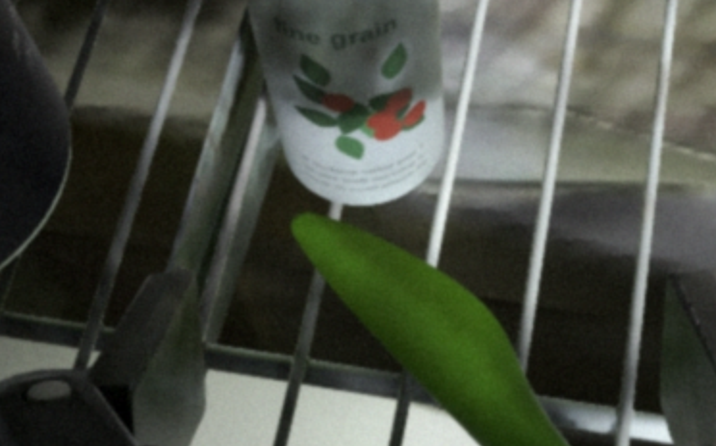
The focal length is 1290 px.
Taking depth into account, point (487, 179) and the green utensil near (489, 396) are 50 centimetres apart.
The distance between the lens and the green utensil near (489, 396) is 28 centimetres.
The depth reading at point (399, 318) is 30 centimetres.
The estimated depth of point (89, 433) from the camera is 13 centimetres.
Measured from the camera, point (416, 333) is 29 centimetres away.
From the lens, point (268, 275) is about 100 centimetres away.
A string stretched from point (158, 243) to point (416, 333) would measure 71 centimetres.
